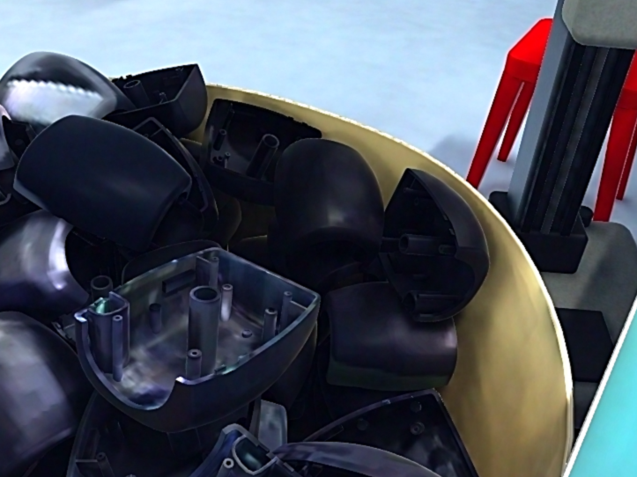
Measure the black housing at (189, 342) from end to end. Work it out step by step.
Real size ≈ 13.8 cm
Edge pixels: (96, 389), (302, 286)
Apparent size = √((302 - 96)² + (389 - 286)²) = 230 px
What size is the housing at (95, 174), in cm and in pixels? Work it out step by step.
Real size ≈ 12.1 cm
Edge pixels: (31, 142), (167, 210)
Apparent size = √((167 - 31)² + (210 - 142)²) = 152 px
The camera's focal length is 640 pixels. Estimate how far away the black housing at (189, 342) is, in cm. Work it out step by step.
Distance = focal length · real size / apparent size = 640 · 13.8 / 230 = 38.4 cm
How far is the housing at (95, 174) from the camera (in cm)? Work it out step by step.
Distance = focal length · real size / apparent size = 640 · 12.1 / 152 = 50.9 cm
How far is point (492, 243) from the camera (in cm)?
58.7
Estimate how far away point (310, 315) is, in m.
0.40
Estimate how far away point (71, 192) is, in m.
0.52
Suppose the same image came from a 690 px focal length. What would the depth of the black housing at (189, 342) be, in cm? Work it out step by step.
Distance = focal length · real size / apparent size = 690 · 13.8 / 230 = 41.4 cm
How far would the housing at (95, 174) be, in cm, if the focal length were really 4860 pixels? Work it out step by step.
Distance = focal length · real size / apparent size = 4860 · 12.1 / 152 = 386.9 cm
